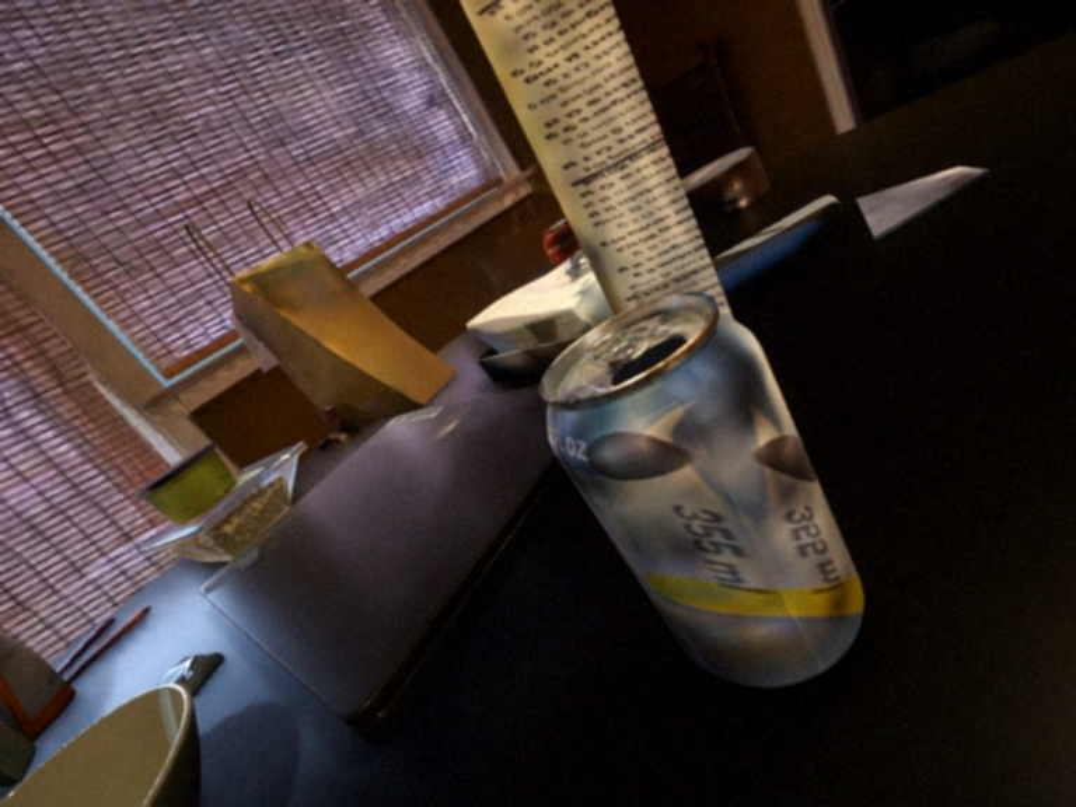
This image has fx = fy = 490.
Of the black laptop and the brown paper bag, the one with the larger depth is the brown paper bag.
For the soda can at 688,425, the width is 5.9 cm.
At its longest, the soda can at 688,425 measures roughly 12.4 cm.
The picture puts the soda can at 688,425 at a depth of 11.4 cm.
